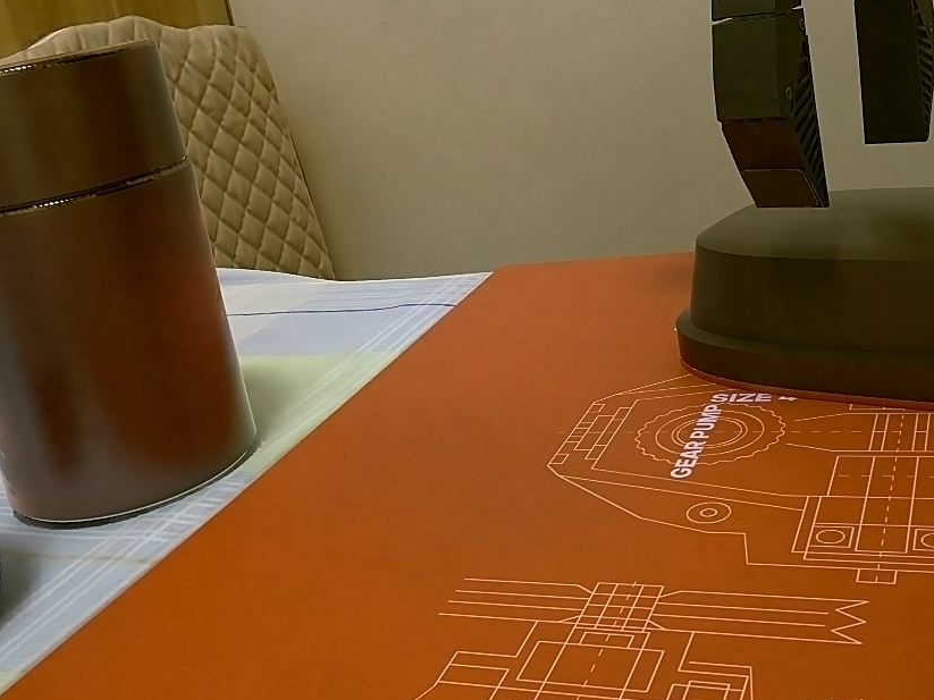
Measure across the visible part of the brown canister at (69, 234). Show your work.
Physical span ≈ 18.1 cm
Edge pixels: (27, 60), (136, 510)
Span in the image = sqrt((136 - 27)^2 + (510 - 60)^2) = 463 px
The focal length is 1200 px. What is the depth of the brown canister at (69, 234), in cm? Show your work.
Depth = focal length * physical span / span in the image = 1200 * 18.1 / 463 = 46.9 cm
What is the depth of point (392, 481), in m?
0.463
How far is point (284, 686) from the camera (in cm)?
33.9
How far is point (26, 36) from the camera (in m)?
1.008
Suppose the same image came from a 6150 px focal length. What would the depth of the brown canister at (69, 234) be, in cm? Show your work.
Depth = focal length * physical span / span in the image = 6150 * 18.1 / 463 = 240.4 cm
